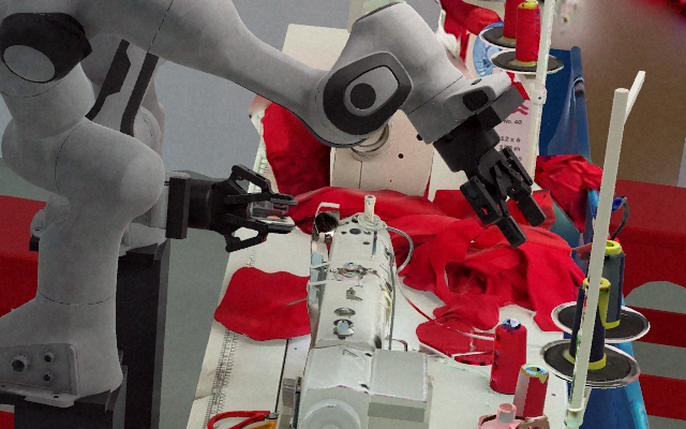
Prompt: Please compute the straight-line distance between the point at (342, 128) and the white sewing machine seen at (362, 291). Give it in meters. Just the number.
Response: 0.38

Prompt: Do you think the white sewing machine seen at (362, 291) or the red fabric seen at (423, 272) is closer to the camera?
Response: white sewing machine

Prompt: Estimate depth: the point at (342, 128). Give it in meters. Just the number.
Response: 2.75

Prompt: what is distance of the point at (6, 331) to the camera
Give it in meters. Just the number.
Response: 3.13

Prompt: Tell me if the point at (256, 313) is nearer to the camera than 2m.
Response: no

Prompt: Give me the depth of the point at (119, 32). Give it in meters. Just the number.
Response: 2.73

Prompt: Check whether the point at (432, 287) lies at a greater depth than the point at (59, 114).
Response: yes

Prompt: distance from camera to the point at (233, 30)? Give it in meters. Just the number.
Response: 2.75

